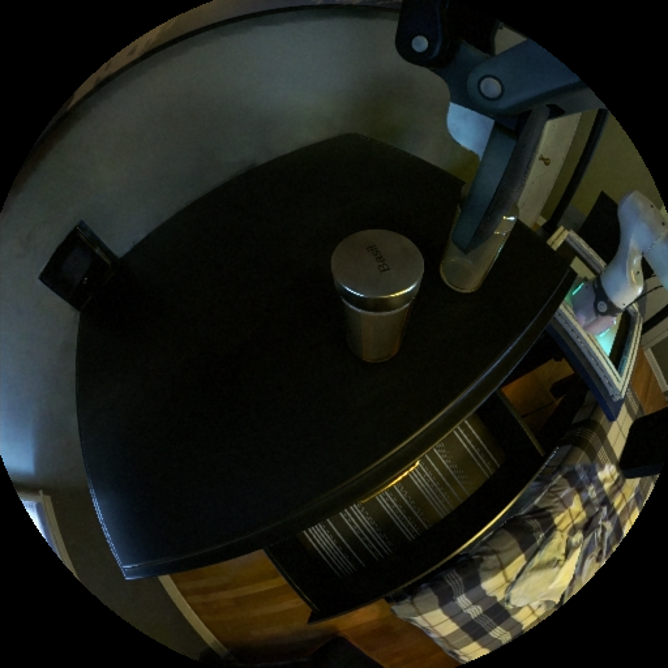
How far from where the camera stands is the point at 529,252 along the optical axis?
21.1 cm

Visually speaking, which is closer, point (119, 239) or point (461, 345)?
point (461, 345)

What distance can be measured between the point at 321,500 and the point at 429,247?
245mm

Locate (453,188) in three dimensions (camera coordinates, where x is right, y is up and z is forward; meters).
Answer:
(0.166, 0.202, 0.270)

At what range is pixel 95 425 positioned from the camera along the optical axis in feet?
0.60

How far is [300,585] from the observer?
0.29m

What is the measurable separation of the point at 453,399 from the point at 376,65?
1.959 ft

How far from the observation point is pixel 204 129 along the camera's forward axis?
256mm

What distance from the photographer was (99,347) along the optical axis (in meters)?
0.23

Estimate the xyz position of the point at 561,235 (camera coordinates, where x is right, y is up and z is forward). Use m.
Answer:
(0.815, 0.353, 0.552)

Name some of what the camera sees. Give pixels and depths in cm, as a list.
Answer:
- jar [381, 334]: 13.3 cm

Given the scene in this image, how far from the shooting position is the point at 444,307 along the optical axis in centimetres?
19.5

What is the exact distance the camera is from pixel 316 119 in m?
0.34

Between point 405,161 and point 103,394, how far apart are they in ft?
1.78

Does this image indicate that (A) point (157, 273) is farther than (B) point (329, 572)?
No

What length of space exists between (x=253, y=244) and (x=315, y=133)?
31.5 cm

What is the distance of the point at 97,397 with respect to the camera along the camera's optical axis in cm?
20.0

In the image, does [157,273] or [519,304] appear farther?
[157,273]
